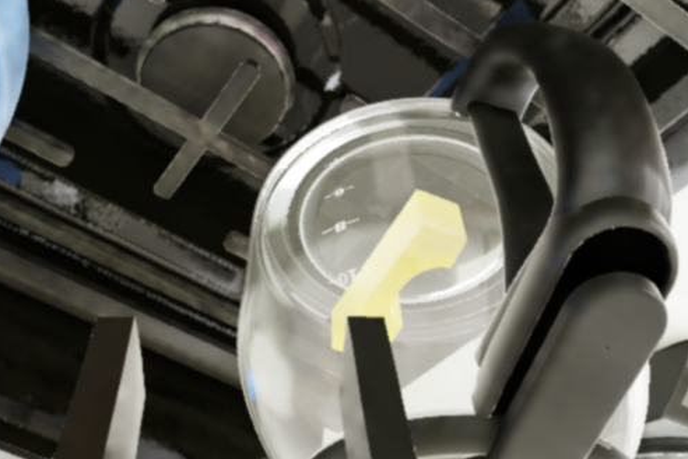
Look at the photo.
**Tell me how much farther the gripper must advance to line up with point x=602, y=386. Give it in cm.**
2.1

**How far is point x=270, y=100 from the end effector fingertips? Give it in cm.**
21.0

**What vertical offset, in the gripper frame, lies between point x=602, y=386 and the gripper's approach axis? Give it in cm. Positive means down.**
3.5

**Quick sanity check: is point x=685, y=307 closer than 10 cm to the end effector tips?**
no

**State the lateral offset of point x=602, y=386 with respect to the gripper tips. Give it in cm. Count right as positive.**
8.6

